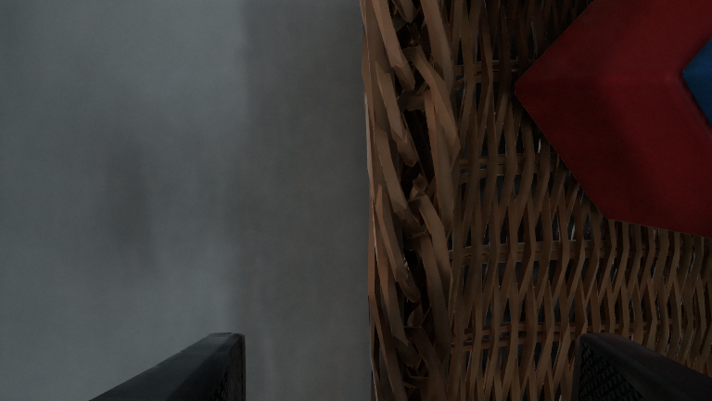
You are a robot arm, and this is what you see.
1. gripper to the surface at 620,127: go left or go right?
Right
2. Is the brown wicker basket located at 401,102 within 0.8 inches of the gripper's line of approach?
No
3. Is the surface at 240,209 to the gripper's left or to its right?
Left
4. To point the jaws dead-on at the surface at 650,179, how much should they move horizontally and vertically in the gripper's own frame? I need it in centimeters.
Right by 5.9 centimeters, up by 2.7 centimeters
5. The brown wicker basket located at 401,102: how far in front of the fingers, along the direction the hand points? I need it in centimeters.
~1.3 centimeters
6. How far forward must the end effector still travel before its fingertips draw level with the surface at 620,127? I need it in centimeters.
~4.0 centimeters
